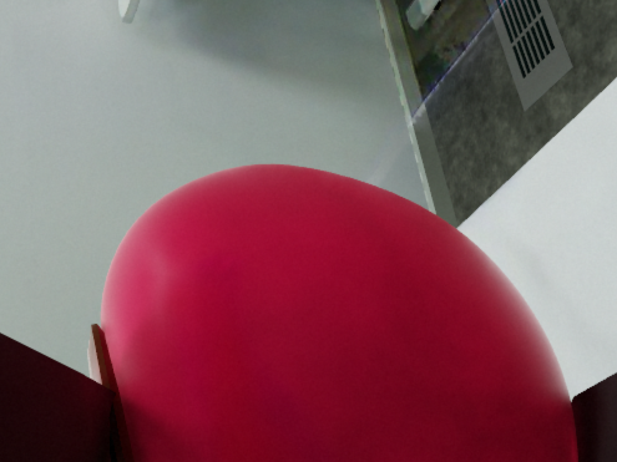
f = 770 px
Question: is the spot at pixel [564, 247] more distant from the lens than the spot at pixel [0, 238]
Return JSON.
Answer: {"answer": false}

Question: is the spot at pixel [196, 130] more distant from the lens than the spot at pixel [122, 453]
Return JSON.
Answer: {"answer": true}

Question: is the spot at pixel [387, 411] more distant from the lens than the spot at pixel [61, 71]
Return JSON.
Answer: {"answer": false}

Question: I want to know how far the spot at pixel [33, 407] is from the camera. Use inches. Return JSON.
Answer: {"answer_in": 3.0}

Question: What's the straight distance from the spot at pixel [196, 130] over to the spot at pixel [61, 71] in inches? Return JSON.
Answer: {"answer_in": 10.8}

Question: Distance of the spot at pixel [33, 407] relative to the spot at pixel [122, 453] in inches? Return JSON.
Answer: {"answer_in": 0.9}

